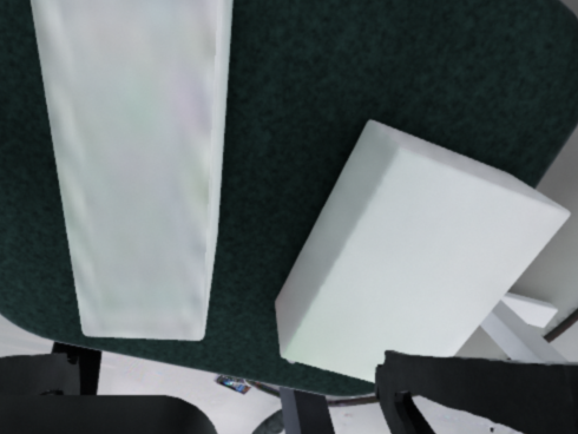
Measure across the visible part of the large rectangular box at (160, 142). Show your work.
Actual size ≈ 9.4 cm
Edges: (53, 142), (223, 142)
Size in pixels = 223 - 53 = 170 px
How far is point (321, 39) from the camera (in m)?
0.281
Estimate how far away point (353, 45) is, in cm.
28.3
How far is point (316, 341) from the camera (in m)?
0.315
